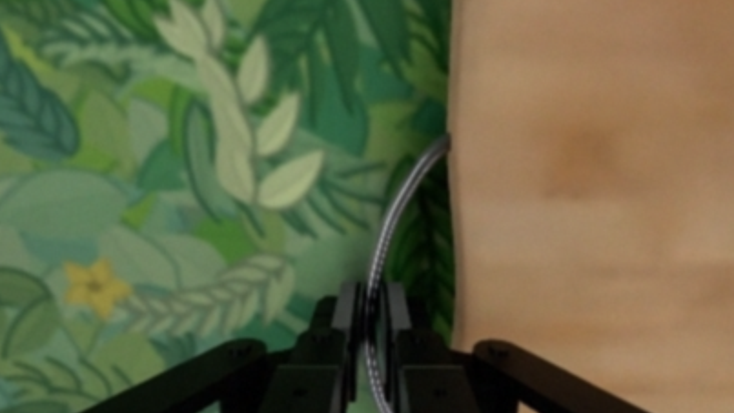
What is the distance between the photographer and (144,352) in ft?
0.549

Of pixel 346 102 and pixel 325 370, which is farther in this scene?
pixel 346 102

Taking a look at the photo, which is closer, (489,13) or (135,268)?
(489,13)

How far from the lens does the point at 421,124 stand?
0.489 feet

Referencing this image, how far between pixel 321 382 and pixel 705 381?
0.136m

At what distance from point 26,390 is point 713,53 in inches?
9.67

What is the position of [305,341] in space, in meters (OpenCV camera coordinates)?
(-0.015, 0.033, 0.112)

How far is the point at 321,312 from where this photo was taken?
5.52 inches

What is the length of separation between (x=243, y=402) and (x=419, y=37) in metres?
0.112

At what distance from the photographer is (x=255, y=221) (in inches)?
6.16

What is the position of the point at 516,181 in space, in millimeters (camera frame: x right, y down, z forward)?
(43, -7, 133)

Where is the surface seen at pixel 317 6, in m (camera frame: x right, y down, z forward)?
(-0.014, -0.060, 0.142)

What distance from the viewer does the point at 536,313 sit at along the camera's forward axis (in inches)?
5.57

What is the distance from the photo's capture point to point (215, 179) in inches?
6.05

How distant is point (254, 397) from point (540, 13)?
0.391 feet

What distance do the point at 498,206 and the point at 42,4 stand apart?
0.478 feet

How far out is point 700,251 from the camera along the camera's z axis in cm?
13.7

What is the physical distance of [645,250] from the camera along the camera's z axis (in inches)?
5.38

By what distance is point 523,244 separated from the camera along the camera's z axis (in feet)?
0.448

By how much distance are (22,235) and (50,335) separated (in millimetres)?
36

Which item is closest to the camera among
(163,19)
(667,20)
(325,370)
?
(325,370)

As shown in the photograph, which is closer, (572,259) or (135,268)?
(572,259)

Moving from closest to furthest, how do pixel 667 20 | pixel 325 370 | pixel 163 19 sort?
pixel 325 370 < pixel 667 20 < pixel 163 19
